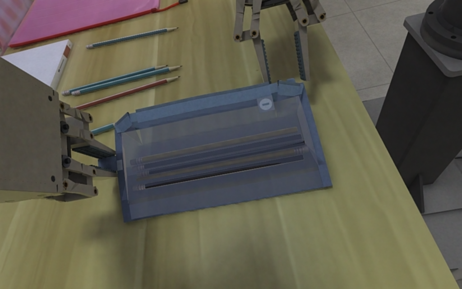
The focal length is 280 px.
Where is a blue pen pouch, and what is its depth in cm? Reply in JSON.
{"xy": [212, 130], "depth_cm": 29.6}
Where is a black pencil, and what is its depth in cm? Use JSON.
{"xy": [257, 166], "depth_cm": 29.1}
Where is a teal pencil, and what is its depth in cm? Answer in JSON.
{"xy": [149, 73], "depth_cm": 44.4}
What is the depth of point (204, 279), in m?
0.260
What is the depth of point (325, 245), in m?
0.254
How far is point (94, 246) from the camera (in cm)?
30.2
